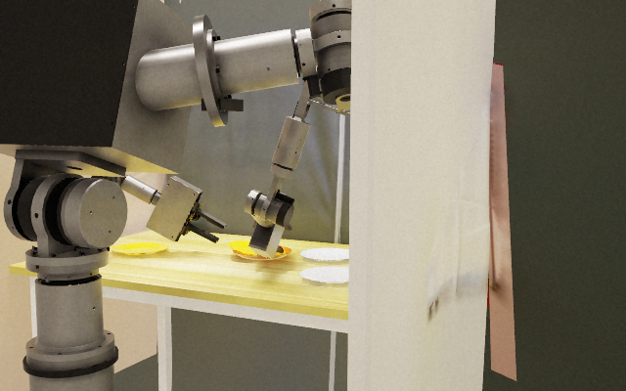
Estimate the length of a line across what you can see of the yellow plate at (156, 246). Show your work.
Physical span ≈ 14.3 cm
Opposite edges: (111, 248), (167, 248)
Span in pixels = 167 - 111 = 56 px
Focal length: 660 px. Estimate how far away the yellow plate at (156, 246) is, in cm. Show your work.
Distance = focal length * physical span / span in pixels = 660 * 14.3 / 56 = 168.5 cm
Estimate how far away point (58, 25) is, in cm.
100.6
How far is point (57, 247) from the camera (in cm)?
101.2
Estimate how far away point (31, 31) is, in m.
1.026
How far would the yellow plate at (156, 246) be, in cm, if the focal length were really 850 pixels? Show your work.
Distance = focal length * physical span / span in pixels = 850 * 14.3 / 56 = 217.1 cm
